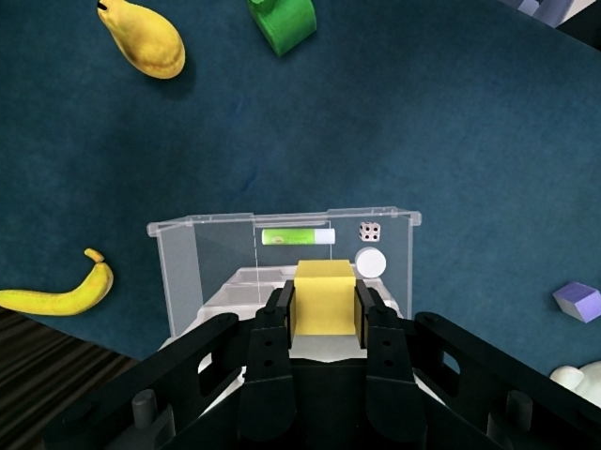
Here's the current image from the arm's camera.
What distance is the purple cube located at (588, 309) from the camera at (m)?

approx. 0.328 m

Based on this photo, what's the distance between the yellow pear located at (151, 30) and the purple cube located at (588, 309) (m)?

approx. 0.674 m

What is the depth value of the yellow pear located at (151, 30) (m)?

approx. 0.290 m

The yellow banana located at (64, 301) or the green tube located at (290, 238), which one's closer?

the green tube

